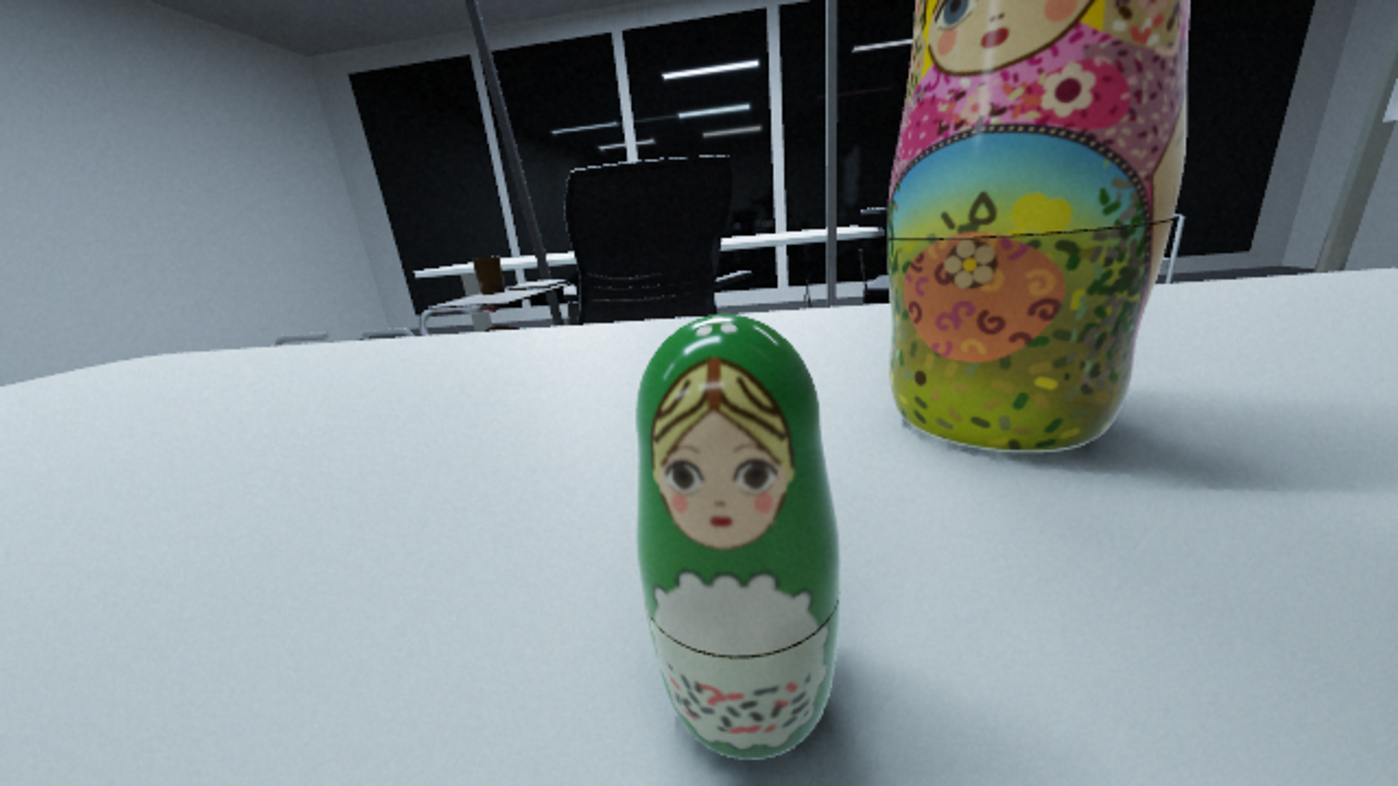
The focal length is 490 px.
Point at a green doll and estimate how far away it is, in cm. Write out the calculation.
Position in the image: (767, 568)
Edges: (738, 314), (738, 654)
Apparent size = 654 − 314 = 340 px
True size ≈ 4.4 cm
Depth = focal length × true size / apparent size = 490 × 4.4 / 340 = 6.3 cm
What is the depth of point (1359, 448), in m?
0.14
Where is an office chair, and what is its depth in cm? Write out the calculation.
Position in the image: (669, 241)
Edges: (570, 245), (722, 234)
Apparent size = √((722 − 570)² + (245 − 234)²) = 152 px
True size ≈ 43.2 cm
Depth = focal length × true size / apparent size = 490 × 43.2 / 152 = 139.3 cm
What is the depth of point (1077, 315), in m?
0.14
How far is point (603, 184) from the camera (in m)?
1.25
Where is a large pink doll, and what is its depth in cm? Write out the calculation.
Position in the image: (1001, 365)
Edges: (1026, 233), (1041, 451)
Apparent size = √((1041 − 1026)² + (451 − 233)²) = 219 px
True size ≈ 6.7 cm
Depth = focal length × true size / apparent size = 490 × 6.7 / 219 = 15.0 cm
